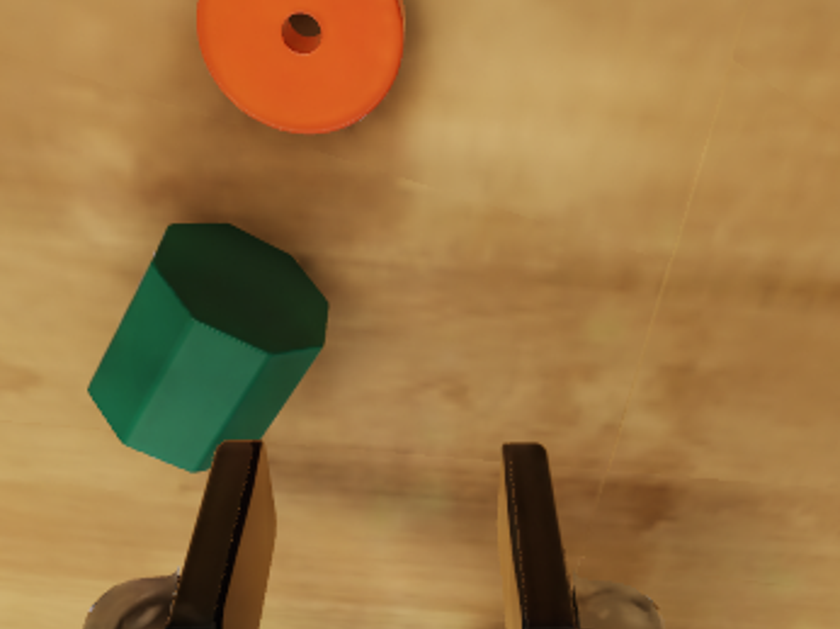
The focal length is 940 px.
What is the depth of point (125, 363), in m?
0.188
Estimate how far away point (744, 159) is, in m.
0.195
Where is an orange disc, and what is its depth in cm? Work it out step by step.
Position in the image: (292, 88)
Edges: (196, 23), (404, 23)
Size in the image = 404 - 196 = 208 px
True size ≈ 3.7 cm
Distance = focal length * true size / size in the image = 940 * 3.7 / 208 = 16.7 cm
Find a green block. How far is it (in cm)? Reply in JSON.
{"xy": [200, 341], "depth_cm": 17.7}
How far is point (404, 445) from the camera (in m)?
0.244
